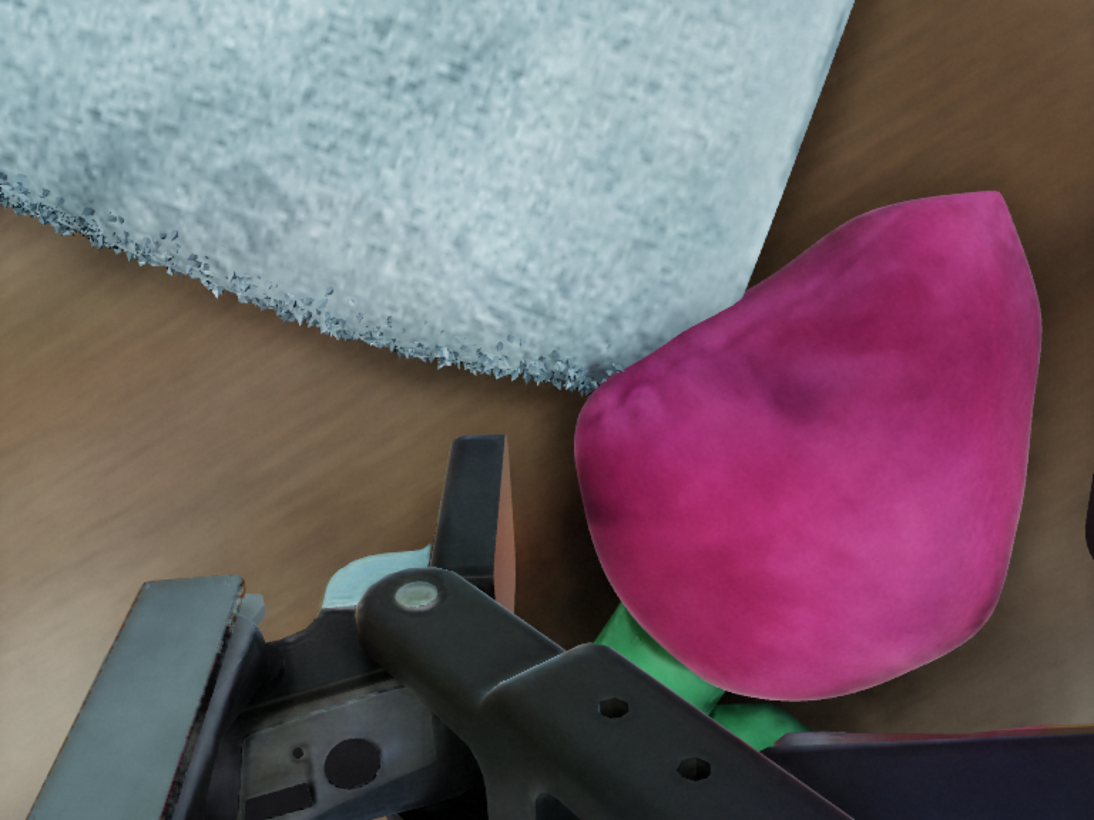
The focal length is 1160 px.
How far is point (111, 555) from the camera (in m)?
0.19
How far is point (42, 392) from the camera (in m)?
0.18
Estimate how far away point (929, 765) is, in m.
0.09
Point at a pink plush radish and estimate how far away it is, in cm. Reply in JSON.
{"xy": [861, 558], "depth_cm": 14.0}
